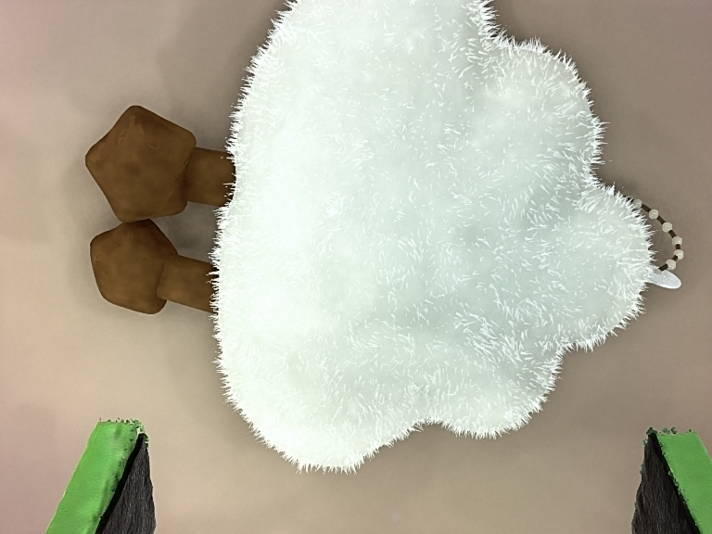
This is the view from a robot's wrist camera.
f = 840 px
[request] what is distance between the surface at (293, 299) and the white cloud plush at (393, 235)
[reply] 2.2 centimetres
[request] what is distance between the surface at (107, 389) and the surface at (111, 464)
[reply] 7.3 centimetres
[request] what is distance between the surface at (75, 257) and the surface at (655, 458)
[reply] 12.7 centimetres
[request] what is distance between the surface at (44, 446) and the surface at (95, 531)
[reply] 10.1 centimetres
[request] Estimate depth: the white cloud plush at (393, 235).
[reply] 14.0 centimetres
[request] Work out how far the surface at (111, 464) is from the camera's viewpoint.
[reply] 13.4 centimetres
